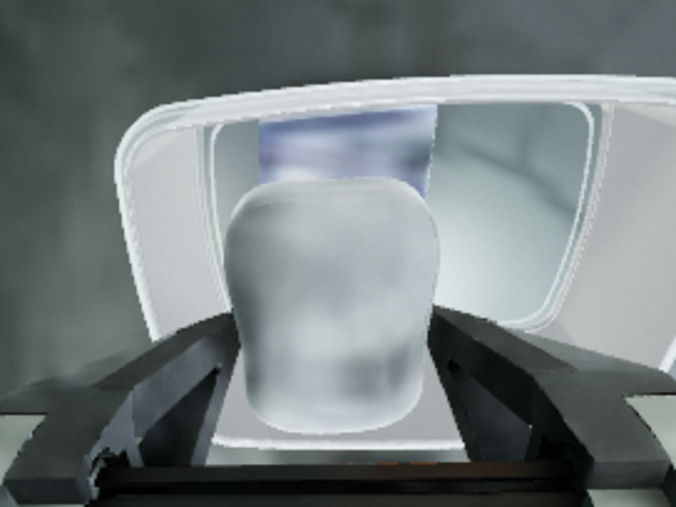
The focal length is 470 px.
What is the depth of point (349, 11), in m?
0.187
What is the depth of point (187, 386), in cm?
11.4
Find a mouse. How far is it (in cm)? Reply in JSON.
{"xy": [292, 292], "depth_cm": 12.1}
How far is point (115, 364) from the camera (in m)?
0.103
